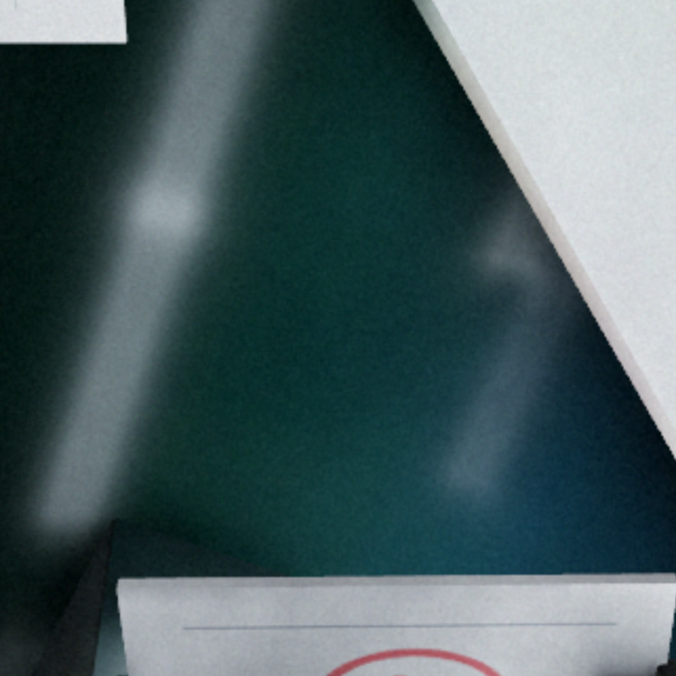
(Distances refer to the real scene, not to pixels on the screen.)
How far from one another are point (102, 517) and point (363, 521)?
0.05 metres

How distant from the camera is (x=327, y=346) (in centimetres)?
22.3

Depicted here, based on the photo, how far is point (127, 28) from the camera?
19.5cm

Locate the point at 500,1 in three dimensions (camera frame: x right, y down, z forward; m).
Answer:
(0.022, -0.045, 0.165)

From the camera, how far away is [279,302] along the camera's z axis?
219 millimetres

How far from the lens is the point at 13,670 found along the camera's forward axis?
25.2 centimetres

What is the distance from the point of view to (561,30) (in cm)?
16.8

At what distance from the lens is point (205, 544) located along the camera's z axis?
0.793 feet

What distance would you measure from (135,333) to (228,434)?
26 mm

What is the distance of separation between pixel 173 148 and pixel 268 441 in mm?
58

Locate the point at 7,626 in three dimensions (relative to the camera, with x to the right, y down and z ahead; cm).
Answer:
(-6.2, 5.5, 24.7)

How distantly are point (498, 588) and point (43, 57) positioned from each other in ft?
0.41

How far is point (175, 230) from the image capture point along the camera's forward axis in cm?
21.1

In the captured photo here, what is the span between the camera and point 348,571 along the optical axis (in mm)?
247

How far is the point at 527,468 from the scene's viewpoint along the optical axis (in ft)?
0.78

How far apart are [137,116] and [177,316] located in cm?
3.6

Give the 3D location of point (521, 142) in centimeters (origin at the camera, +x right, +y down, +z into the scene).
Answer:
(2.6, -2.8, 17.5)
